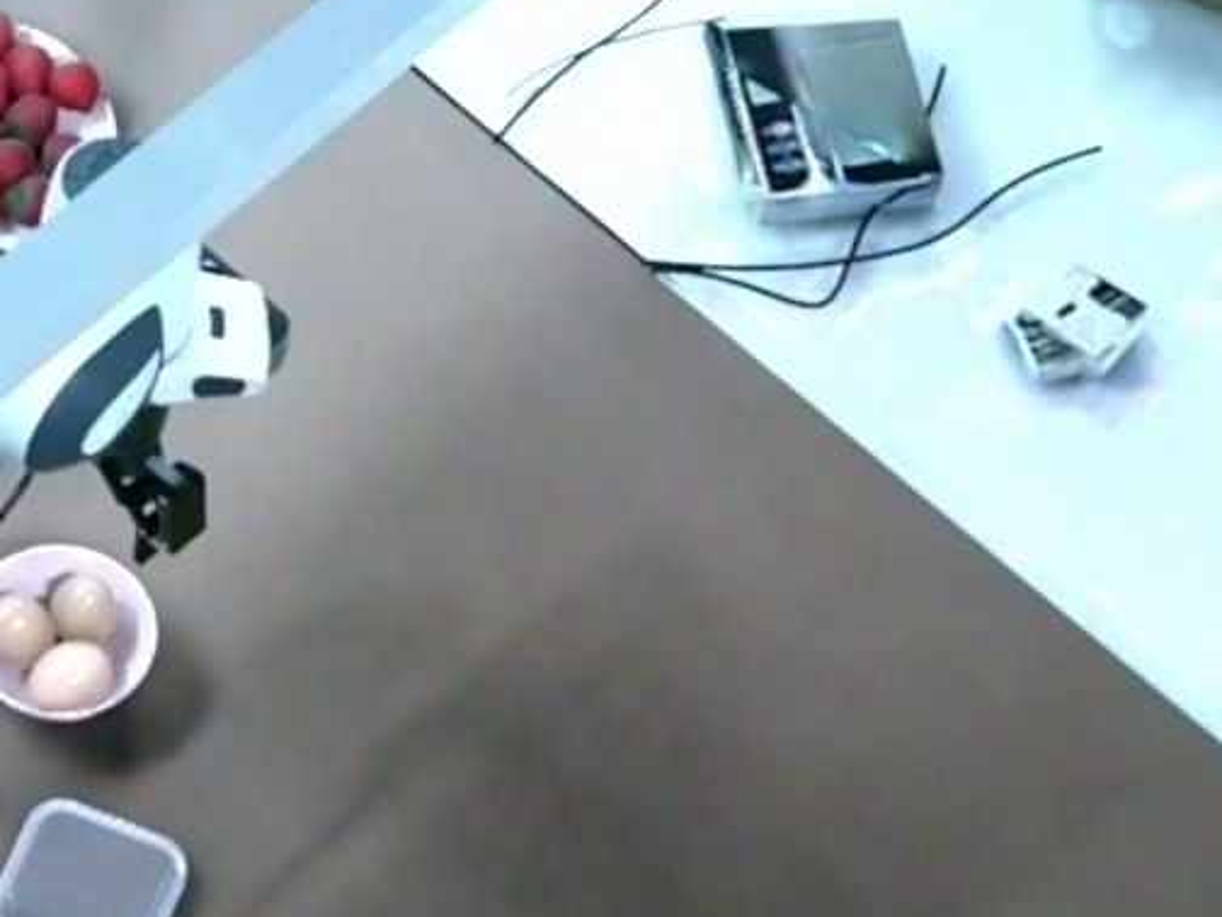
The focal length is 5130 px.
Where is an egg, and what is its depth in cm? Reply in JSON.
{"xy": [15, 634], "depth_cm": 313.7}
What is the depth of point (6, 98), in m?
3.351
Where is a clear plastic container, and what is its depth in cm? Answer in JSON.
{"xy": [95, 874], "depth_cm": 308.5}
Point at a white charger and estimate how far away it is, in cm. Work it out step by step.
Pixel: (1077, 331)
Opposite edges: (1025, 373), (1115, 283)
Size in the image = √((1115 − 1025)² + (373 − 283)²) = 127 px
Actual size ≈ 8.4 cm
Distance = focal length × actual size ÷ size in the image = 5130 × 8.4 ÷ 127 = 339.3 cm
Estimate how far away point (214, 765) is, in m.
3.161
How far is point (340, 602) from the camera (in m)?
3.223
